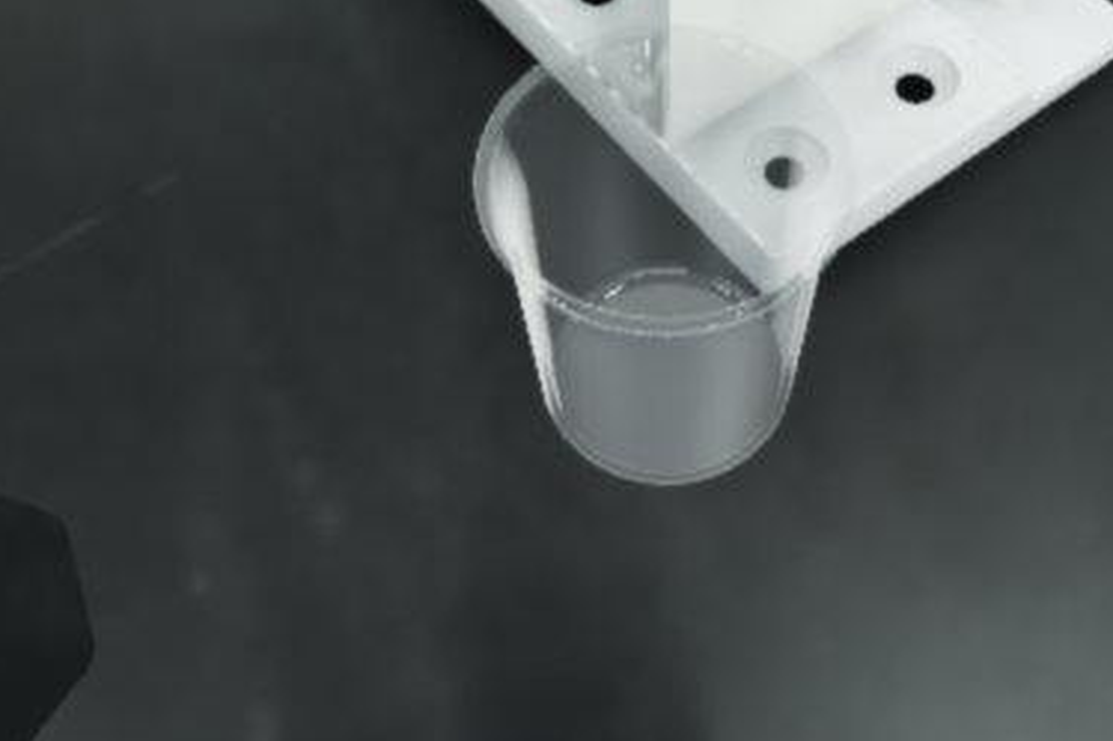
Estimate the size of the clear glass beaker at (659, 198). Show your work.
Real size ≈ 6.7 cm
Edge pixels: (572, 445), (719, 30)
Apparent size = sqrt((719 - 572)^2 + (445 - 30)^2) = 440 px
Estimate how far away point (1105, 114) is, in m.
0.21
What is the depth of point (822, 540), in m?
0.17
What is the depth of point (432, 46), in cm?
22.0
